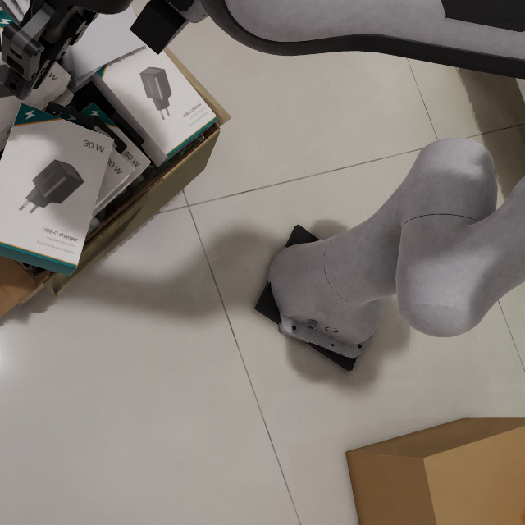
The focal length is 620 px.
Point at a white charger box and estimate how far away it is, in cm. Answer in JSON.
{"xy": [26, 181], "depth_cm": 60.9}
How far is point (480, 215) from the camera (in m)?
0.72
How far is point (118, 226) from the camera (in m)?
0.77
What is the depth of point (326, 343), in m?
1.03
